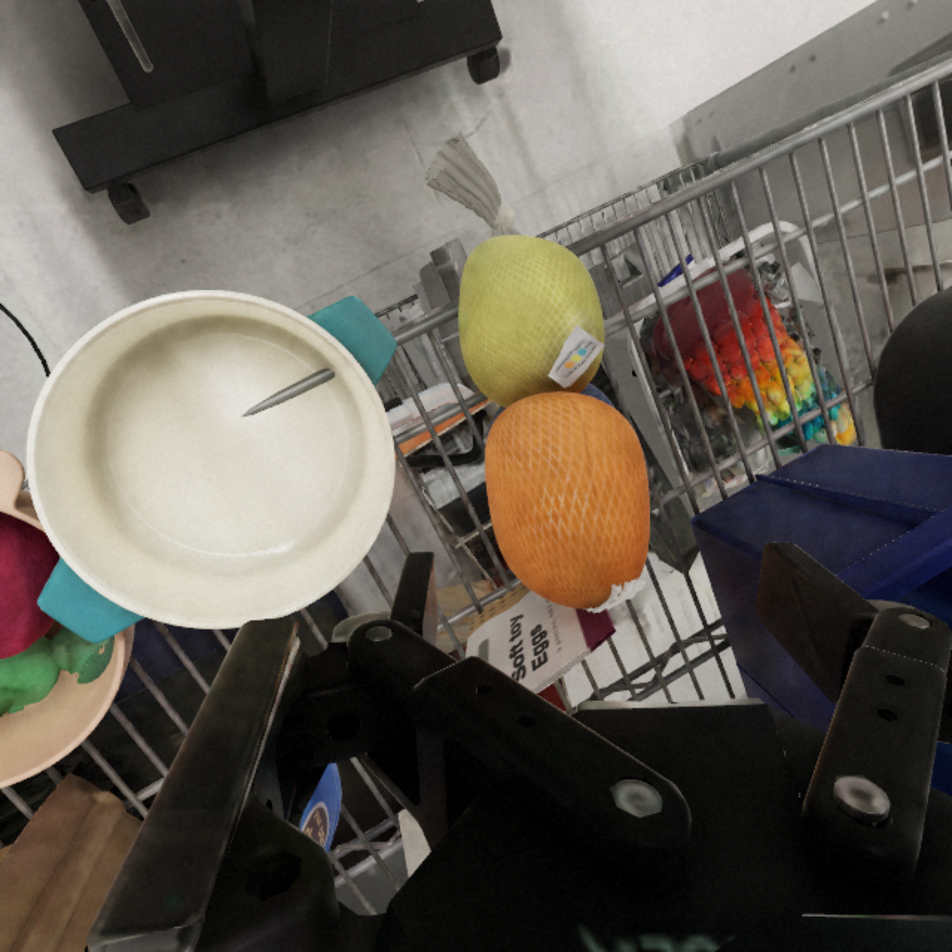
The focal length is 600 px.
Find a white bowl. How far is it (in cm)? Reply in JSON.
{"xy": [145, 515], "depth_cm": 26.5}
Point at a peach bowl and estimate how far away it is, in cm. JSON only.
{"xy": [49, 725], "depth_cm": 25.5}
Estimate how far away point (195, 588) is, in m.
0.252
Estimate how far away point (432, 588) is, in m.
0.144
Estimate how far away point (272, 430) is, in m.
0.276
